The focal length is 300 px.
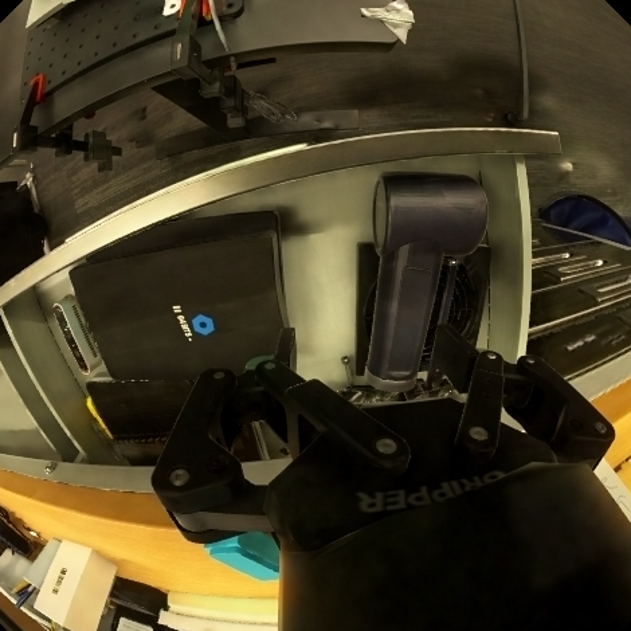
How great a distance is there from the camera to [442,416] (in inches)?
3.23

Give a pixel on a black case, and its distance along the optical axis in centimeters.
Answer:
[172, 293], 21.9 centimeters

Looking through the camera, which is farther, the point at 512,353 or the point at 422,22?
the point at 422,22

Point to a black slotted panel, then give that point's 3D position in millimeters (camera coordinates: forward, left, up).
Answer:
(565, 309), at (307, -339, 11)

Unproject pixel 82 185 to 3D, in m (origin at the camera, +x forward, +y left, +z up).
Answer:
(0.900, 0.965, 0.547)

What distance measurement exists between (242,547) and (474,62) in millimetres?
1440

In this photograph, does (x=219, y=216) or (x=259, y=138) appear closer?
(x=219, y=216)

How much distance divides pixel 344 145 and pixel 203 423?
154mm

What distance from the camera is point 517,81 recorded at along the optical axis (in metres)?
0.761

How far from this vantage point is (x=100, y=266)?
20.8cm

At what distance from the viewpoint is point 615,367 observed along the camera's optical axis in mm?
197

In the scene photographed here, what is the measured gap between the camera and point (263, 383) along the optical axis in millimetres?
103

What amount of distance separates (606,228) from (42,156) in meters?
2.333

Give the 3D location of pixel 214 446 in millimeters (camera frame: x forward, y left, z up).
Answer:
(70, 26, -34)

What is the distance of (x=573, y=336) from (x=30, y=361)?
2.085ft

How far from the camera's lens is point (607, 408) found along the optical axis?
0.164m

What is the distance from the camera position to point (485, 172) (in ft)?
0.693

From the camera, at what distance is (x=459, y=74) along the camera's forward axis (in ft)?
2.556
